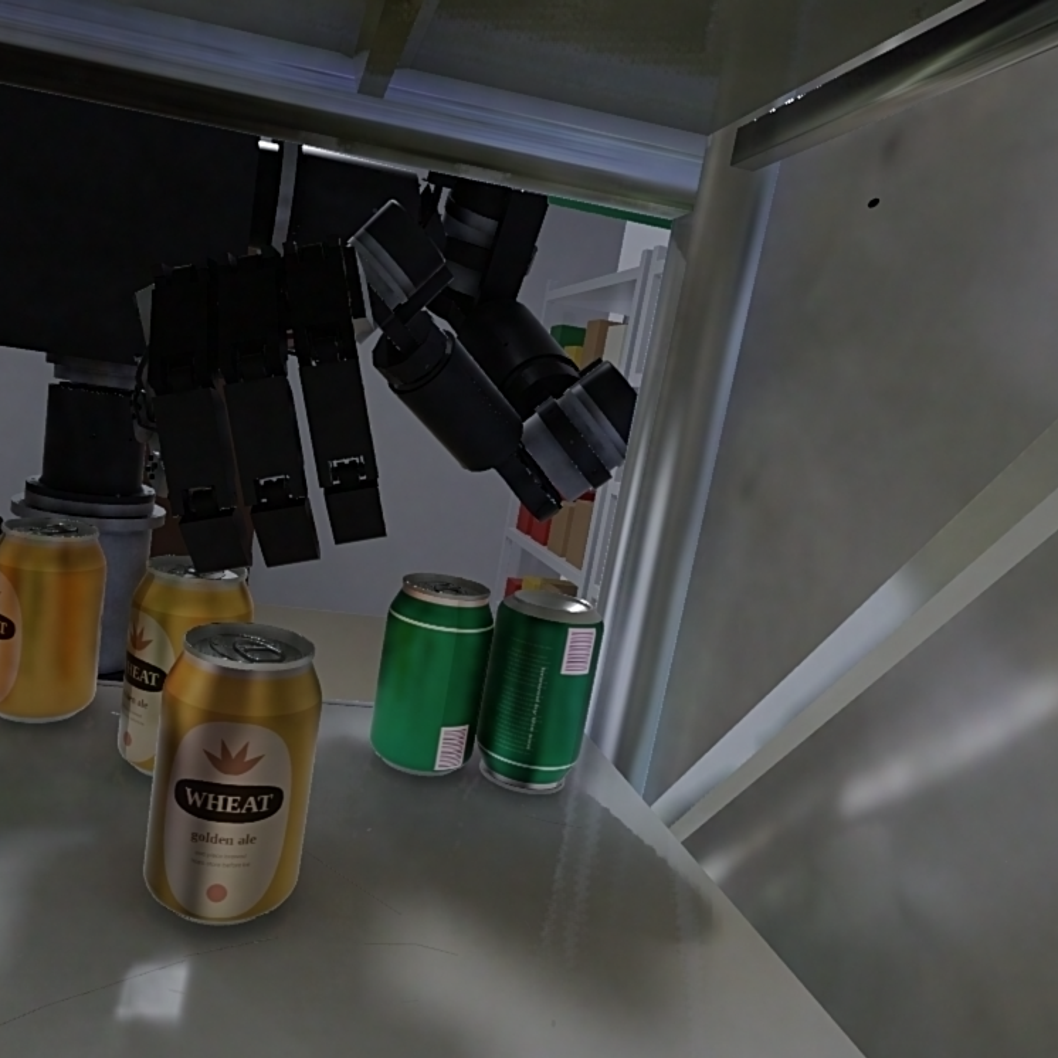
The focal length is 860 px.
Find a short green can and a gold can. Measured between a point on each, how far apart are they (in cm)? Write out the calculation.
Short green can: pixel (543, 731), depth ≈ 50.5 cm
Gold can: pixel (39, 579), depth ≈ 48.6 cm
Gap across the image ≈ 30.3 cm
Depth gap = 50.5 - 48.6 = 1.9 cm
Distance = sqrt(gap across the image^2 + depth gap^2) = sqrt(30.3^2 + 1.9^2) = 30.4 cm
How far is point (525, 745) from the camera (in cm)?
50.8
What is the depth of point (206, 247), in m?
0.945
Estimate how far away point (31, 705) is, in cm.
50.0
